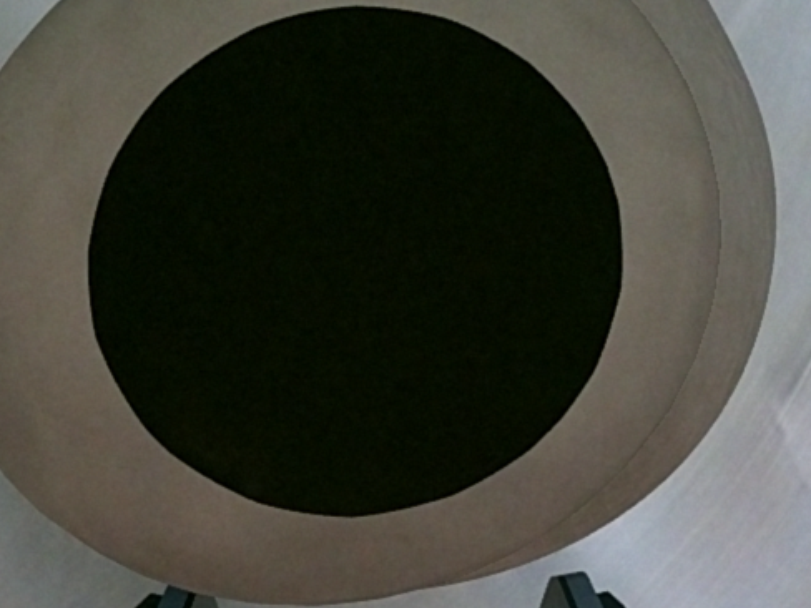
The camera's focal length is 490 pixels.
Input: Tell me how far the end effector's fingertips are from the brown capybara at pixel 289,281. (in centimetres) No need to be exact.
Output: ~9 centimeters
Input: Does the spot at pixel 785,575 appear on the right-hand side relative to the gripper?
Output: yep
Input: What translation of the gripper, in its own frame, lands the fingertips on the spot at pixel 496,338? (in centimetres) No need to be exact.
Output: right: 3 centimeters, then up: 4 centimeters, then forward: 5 centimeters
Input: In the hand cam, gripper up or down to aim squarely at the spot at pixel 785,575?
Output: down
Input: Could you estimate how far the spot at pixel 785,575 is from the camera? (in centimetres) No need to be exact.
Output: ~12 centimeters
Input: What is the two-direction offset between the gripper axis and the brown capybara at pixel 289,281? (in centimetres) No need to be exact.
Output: left: 3 centimeters, then up: 5 centimeters
